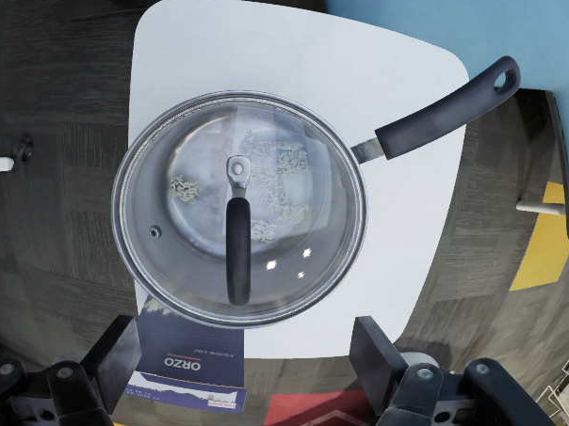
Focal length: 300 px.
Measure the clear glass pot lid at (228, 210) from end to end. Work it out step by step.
True size ≈ 16.4 cm
Edges: (119, 210), (361, 210)
Size in pixels = 361 - 119 = 242 px
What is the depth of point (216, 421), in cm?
130.6
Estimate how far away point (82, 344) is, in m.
1.154
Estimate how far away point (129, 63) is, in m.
0.836
